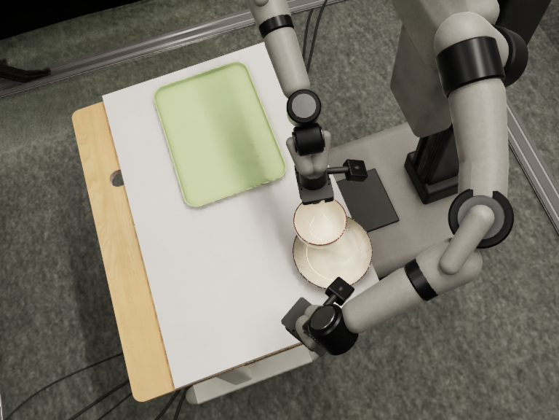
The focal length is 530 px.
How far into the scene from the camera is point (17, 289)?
1.901 m

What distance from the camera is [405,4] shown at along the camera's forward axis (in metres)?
0.947

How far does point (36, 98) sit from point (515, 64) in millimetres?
1979

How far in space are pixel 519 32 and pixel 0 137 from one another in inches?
77.28

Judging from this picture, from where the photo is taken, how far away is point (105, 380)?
1.757m

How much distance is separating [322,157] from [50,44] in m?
1.800

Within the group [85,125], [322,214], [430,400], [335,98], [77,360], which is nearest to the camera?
[322,214]

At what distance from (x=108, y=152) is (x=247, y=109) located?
0.385 m

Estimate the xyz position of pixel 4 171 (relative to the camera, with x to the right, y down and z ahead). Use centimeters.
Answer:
(-109.1, -15.1, 209.0)

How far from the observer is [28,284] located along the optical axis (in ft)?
6.254

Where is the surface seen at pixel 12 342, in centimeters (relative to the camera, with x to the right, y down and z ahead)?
(-92.8, 45.8, 183.1)

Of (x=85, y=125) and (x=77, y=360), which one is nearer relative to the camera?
(x=85, y=125)

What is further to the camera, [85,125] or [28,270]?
[28,270]

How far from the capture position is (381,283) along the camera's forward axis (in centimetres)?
80.9

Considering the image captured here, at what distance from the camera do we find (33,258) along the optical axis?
6.369 feet

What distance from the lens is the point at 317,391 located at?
169.0 cm

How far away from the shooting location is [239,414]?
1.684m
